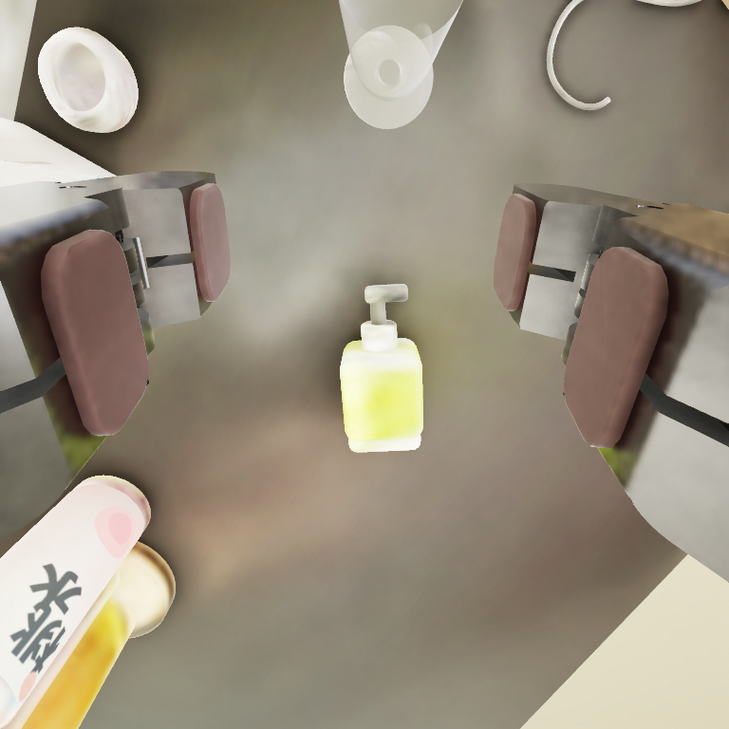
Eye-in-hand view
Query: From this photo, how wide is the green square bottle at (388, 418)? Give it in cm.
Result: 5 centimeters.
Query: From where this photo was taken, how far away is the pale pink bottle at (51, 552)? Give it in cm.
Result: 28 centimeters.
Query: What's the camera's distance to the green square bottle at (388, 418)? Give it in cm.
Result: 29 centimeters.
